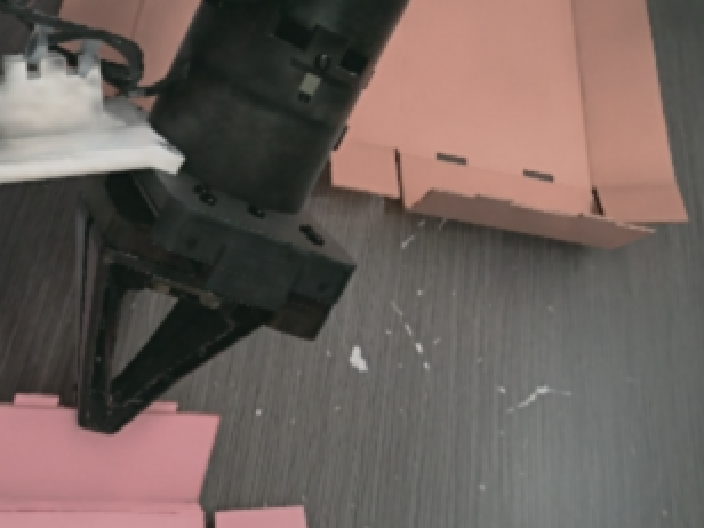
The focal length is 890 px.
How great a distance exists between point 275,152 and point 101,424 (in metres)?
0.118

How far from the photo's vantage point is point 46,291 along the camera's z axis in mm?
364

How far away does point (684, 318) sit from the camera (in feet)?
1.443

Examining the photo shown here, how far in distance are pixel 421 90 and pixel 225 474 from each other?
223 mm

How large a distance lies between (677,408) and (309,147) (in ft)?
0.769

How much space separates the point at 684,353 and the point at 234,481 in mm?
215

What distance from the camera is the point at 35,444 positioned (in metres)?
0.301

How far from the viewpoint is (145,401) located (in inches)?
12.13

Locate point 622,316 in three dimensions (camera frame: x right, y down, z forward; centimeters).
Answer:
(12.2, 2.3, 43.2)

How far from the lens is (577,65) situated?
50.0 centimetres

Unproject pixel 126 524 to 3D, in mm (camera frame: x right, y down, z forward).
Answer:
(-82, 94, 323)

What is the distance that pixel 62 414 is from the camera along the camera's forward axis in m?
0.302

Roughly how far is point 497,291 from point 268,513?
0.491 ft

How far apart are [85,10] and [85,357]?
8.60 inches

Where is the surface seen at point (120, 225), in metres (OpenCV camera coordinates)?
(-0.069, -0.011, 0.257)

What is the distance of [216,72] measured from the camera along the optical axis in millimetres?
254

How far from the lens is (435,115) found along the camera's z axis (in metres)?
0.459

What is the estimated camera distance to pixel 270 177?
26.4 cm
